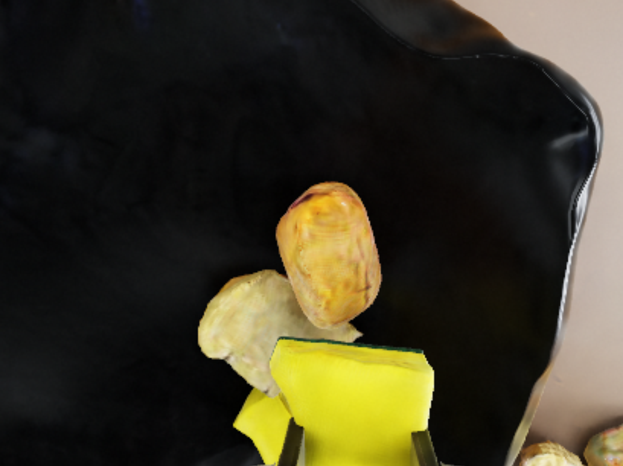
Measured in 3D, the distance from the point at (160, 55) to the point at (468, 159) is 13.6 cm.
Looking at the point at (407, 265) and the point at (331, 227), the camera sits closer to the point at (331, 227).
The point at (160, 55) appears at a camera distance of 18.2 cm.
